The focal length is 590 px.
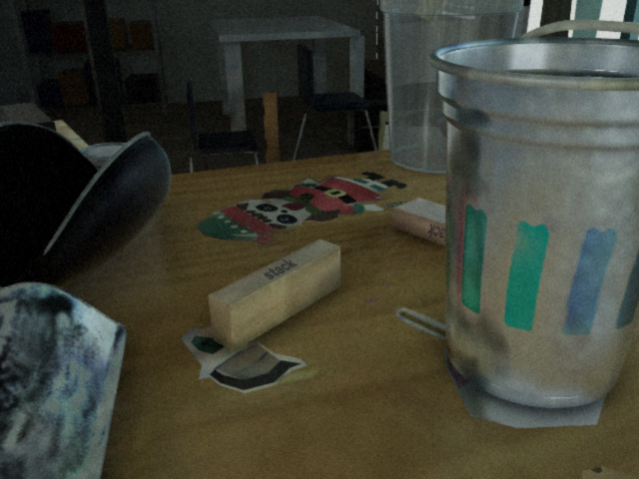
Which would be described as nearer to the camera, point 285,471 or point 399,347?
point 285,471

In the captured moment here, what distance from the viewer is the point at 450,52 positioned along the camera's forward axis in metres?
0.225

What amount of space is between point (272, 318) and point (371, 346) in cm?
4.8

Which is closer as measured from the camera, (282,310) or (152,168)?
(282,310)

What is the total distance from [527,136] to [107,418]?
0.161 metres

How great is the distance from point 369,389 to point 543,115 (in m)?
0.124

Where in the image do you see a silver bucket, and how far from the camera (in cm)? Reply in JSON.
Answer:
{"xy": [600, 171], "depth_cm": 17.4}

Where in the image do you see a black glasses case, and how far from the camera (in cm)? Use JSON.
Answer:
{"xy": [9, 205], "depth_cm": 35.4}

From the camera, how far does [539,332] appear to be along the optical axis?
205 millimetres

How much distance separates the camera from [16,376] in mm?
204

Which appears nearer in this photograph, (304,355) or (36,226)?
(304,355)

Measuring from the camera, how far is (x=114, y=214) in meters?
0.292

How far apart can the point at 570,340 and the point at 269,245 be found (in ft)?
0.643

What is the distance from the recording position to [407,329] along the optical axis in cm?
27.2

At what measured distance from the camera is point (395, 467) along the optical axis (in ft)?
0.647

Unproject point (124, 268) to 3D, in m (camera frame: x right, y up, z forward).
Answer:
(-0.110, -0.017, 0.334)

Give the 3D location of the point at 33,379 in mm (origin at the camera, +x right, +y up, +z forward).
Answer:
(-98, -48, 203)

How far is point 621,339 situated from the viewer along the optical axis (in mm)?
211

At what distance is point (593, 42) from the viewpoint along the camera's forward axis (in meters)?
0.236
